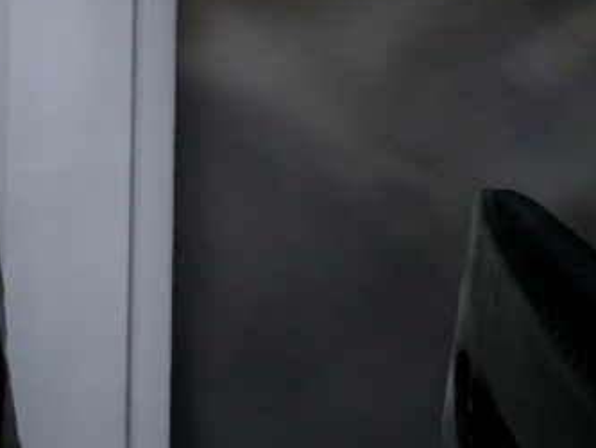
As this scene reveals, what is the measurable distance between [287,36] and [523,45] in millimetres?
35

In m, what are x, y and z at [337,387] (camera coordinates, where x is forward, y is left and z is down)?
(0.176, -0.005, 0.022)

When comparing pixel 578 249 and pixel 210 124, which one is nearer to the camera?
pixel 578 249

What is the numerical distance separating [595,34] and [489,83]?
0.018m

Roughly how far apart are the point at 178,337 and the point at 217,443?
1.5cm

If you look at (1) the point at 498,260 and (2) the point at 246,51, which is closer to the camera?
(1) the point at 498,260

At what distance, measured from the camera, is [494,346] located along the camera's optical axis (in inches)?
3.21

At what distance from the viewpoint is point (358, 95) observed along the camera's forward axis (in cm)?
17.7

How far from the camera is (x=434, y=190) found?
0.590 feet

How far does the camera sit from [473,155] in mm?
181

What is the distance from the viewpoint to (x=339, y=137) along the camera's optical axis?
0.177m

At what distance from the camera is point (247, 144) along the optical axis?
0.569ft

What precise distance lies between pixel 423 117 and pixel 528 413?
4.29 inches

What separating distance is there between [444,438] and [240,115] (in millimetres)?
85

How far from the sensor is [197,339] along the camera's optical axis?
6.74 inches

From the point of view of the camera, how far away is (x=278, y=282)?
0.571 ft

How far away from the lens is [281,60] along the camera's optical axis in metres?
0.175

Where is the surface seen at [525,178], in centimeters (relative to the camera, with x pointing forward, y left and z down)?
(18.3, -3.2, -0.7)

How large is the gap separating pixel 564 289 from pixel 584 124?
113 mm

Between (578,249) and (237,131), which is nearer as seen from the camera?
(578,249)

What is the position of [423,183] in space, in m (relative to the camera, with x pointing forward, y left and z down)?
(0.179, -0.018, -0.006)
